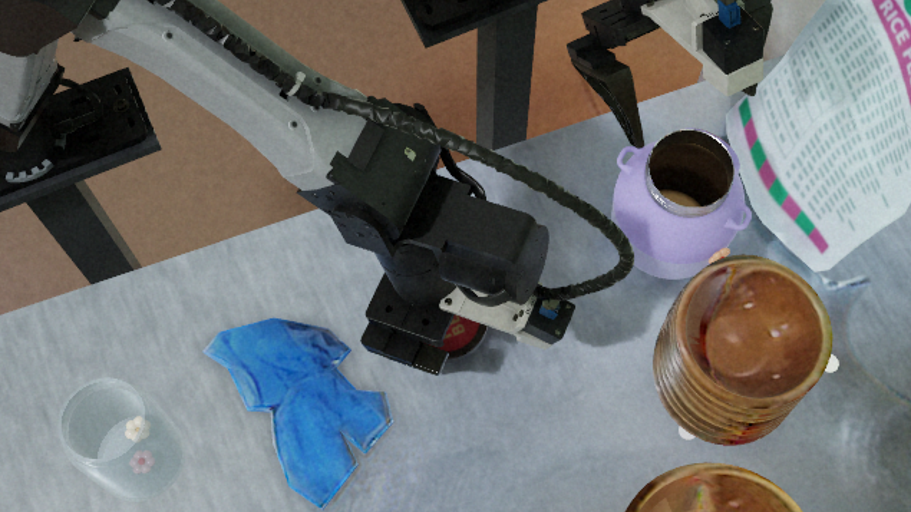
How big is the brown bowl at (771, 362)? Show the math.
Physical span: about 11.5 cm
Edges: (695, 276), (809, 390)
Span in pixels = sqrt((809 - 695)^2 + (390 - 276)^2) = 161 px
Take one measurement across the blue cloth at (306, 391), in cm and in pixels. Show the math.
Physical span: about 14.4 cm
Edges: (261, 321), (355, 467)
Span in pixels = sqrt((355 - 261)^2 + (467 - 321)^2) = 174 px
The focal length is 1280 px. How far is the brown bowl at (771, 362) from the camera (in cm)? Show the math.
Depth = focal length * physical span / span in pixels = 1280 * 11.5 / 161 = 91.4 cm
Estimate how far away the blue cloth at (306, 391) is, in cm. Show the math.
Depth = focal length * physical span / span in pixels = 1280 * 14.4 / 174 = 105.9 cm
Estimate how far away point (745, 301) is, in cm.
96.9
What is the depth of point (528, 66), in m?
1.358
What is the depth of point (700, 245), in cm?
101.4
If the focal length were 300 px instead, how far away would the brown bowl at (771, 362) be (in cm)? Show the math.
Depth = focal length * physical span / span in pixels = 300 * 11.5 / 161 = 21.4 cm
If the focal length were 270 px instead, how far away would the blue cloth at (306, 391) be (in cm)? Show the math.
Depth = focal length * physical span / span in pixels = 270 * 14.4 / 174 = 22.3 cm
